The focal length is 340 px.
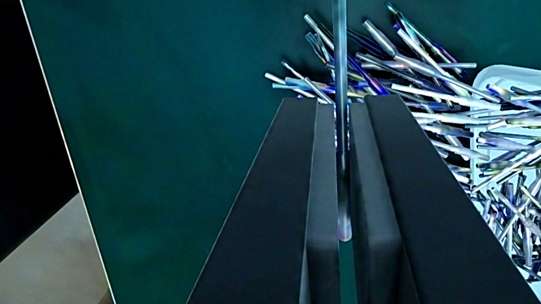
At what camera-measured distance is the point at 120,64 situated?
170 mm

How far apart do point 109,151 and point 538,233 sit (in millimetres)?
230

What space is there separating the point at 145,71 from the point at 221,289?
0.527 ft

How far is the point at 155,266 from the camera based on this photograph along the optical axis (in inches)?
9.11

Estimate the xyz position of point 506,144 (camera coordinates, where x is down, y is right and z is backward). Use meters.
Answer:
(-0.004, 0.112, -0.144)

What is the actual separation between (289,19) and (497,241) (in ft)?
0.459

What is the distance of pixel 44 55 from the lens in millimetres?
173

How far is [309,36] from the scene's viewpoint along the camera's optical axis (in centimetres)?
14.7

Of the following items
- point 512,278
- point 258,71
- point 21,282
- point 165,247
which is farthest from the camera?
point 21,282

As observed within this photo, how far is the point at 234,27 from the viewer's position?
0.154 metres

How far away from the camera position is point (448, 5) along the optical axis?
13.4cm

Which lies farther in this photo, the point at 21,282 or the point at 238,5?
the point at 21,282

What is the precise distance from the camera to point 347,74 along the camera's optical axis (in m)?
0.141

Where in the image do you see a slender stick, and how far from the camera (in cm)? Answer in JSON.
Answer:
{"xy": [427, 85], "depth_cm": 13.8}

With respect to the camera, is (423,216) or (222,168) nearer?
(423,216)

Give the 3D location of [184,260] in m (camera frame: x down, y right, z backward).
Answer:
(0.068, -0.052, -0.226)

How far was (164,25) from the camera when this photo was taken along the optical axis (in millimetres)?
158

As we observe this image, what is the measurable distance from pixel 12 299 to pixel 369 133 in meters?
1.868
